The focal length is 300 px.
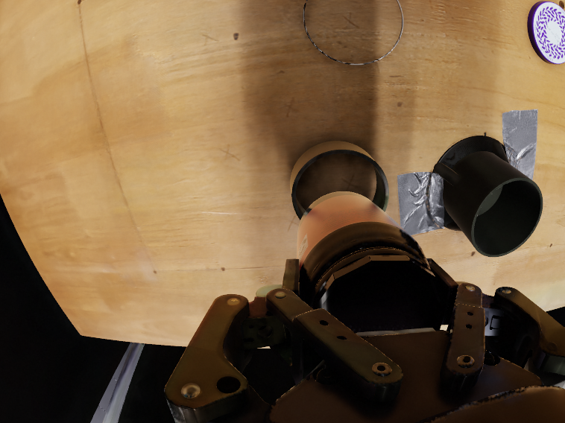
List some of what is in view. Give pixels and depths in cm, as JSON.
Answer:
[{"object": "black jar holder", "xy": [509, 221], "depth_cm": 23.0}, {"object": "tape roll core", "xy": [352, 148], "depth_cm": 22.9}]

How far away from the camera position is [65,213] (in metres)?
0.293

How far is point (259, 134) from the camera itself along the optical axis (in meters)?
0.246

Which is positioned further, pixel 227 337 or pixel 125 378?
pixel 125 378

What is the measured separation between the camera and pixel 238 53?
0.700 feet

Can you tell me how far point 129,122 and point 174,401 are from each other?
0.823 feet

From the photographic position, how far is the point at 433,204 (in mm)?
261

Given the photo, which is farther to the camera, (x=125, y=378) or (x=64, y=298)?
(x=125, y=378)

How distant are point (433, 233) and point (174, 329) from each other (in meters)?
0.356

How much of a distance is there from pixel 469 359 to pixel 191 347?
83 millimetres

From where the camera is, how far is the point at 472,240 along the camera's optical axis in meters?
0.207

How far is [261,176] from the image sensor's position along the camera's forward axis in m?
0.264

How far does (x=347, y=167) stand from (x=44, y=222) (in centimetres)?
37.3

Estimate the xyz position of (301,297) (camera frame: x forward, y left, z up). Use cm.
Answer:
(13.7, -0.9, -4.1)

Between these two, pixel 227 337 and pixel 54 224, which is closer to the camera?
pixel 227 337

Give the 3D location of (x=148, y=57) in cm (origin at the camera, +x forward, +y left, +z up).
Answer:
(21.4, 11.5, 13.2)

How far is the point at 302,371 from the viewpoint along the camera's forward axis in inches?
3.67

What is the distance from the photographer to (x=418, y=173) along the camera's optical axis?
9.95 inches
